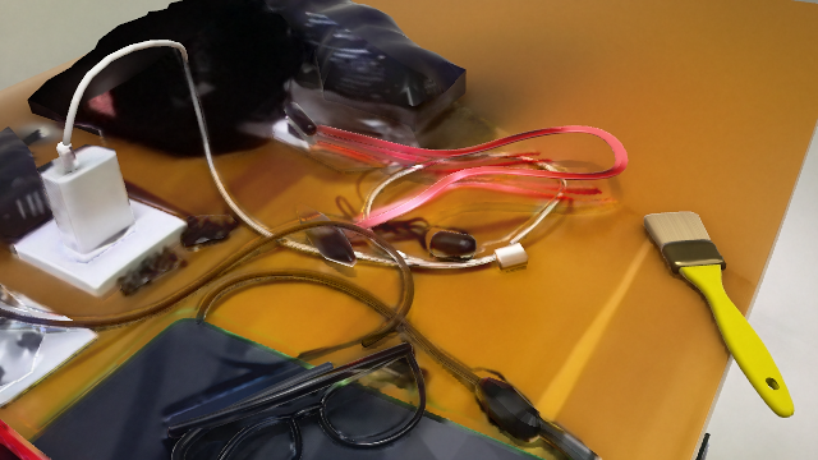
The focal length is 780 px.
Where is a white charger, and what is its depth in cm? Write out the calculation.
Position in the image: (84, 222)
Opposite edges: (51, 207), (123, 183)
Size in pixels = sqrt((123 - 51)**2 + (207 - 183)**2) = 76 px
True size ~ 5.2 cm
Depth = focal length * true size / size in pixels = 780 * 5.2 / 76 = 53.4 cm
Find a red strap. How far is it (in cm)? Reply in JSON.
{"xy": [619, 166], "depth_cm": 61.2}
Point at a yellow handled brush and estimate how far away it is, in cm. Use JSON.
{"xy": [756, 359], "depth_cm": 47.3}
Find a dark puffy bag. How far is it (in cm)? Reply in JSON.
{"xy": [357, 77], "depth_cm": 78.6}
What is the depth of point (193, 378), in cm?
48.3
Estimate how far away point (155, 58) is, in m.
0.79
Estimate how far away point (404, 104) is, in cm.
74.6
